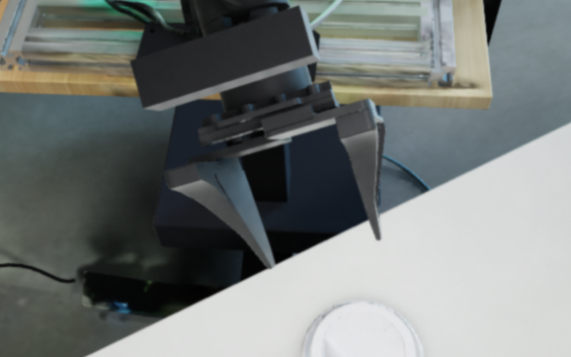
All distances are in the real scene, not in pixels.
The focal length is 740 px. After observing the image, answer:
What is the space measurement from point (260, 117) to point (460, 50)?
525 millimetres

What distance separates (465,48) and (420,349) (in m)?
0.45

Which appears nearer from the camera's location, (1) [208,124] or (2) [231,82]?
(2) [231,82]

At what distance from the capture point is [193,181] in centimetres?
42.0

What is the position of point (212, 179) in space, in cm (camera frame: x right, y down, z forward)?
(-4.3, 0.1, 44.2)

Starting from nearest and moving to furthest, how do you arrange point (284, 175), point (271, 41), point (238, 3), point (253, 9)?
point (271, 41), point (238, 3), point (253, 9), point (284, 175)

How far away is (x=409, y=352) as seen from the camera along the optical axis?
1.767 ft

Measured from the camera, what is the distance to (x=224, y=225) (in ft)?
4.72

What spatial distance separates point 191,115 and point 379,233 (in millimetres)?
1139

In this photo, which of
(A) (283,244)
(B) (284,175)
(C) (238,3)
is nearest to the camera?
(C) (238,3)

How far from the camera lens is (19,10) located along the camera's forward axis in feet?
2.96

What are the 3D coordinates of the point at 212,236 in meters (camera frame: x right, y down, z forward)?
(-0.143, 0.115, 1.465)

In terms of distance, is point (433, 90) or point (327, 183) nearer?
point (433, 90)

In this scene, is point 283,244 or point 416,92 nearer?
point 416,92

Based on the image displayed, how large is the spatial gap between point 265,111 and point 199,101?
121.1 centimetres

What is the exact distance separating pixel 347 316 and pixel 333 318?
1.1 cm

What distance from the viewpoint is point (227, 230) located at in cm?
143.9

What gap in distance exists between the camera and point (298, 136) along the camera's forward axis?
154.1cm

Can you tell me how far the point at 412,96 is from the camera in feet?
2.79

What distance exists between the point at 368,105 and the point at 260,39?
0.248 feet

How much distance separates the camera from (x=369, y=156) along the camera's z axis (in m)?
0.44

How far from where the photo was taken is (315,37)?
828 millimetres

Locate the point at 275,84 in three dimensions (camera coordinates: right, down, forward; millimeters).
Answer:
(-6, -55, 432)
